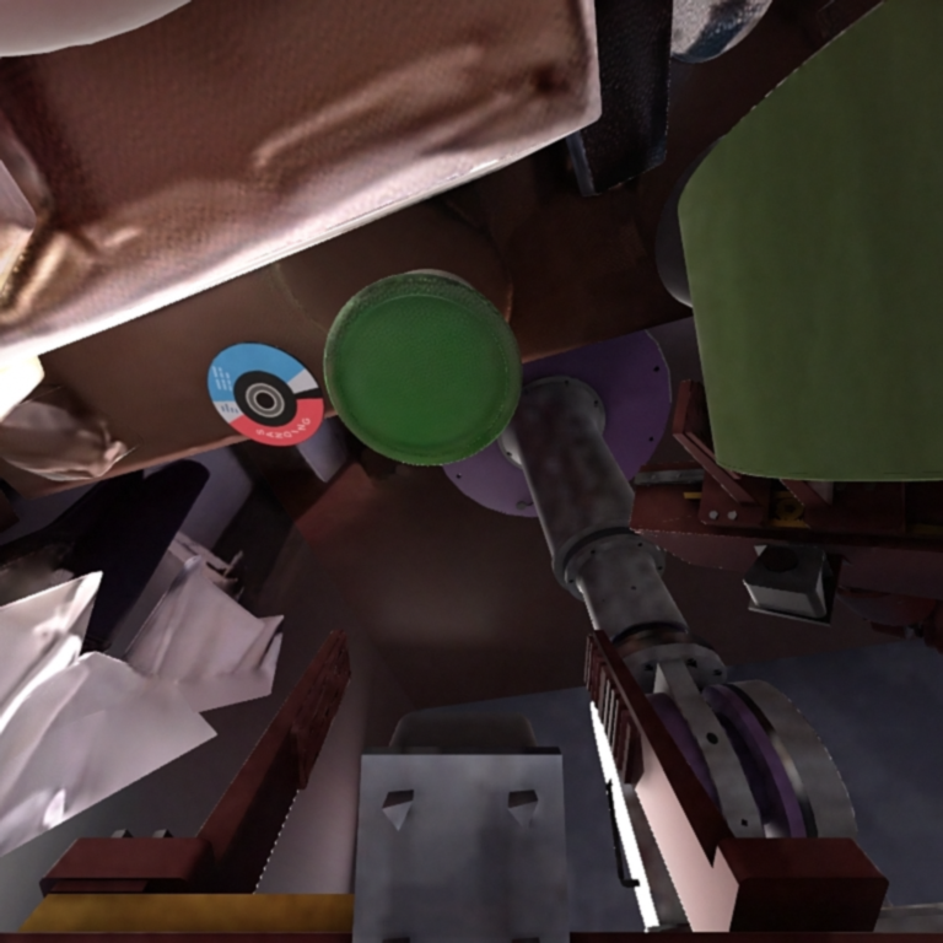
Measured from the fingertips, the surface at [301, 422] is 26 centimeters away.
Looking down the gripper's axis, the fingertips are behind the surface at [900, 636] by 11 centimeters.
With respect to the gripper tips, the lateral displacement of the surface at [900, 636] is 31 centimeters to the right.
Relative to the end effector, the surface at [686, 636] falls on the right.
Counting only the direction the gripper points, the surface at [686, 636] is ahead of the jaw tips by 20 centimeters.
